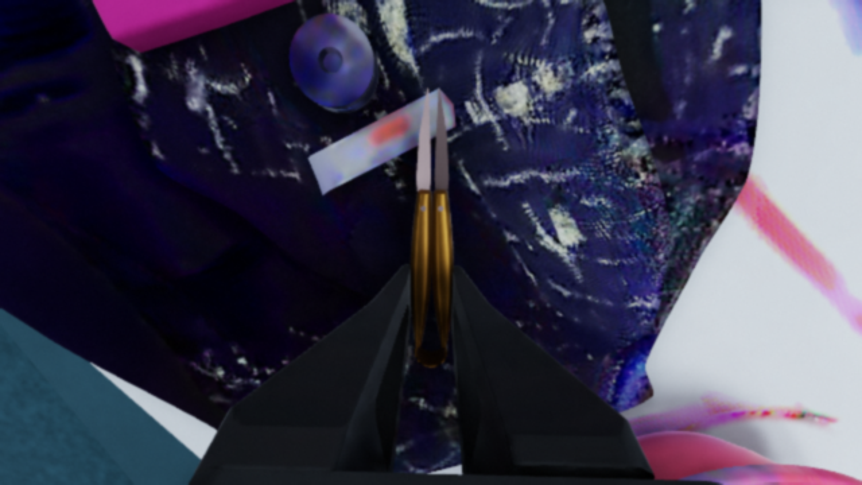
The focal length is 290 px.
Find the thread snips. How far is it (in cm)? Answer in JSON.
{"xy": [427, 208], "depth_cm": 10.1}
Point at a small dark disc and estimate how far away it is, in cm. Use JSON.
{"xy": [336, 81], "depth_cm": 9.6}
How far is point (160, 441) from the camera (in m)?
1.104
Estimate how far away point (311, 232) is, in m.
0.125
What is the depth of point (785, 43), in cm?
13.1
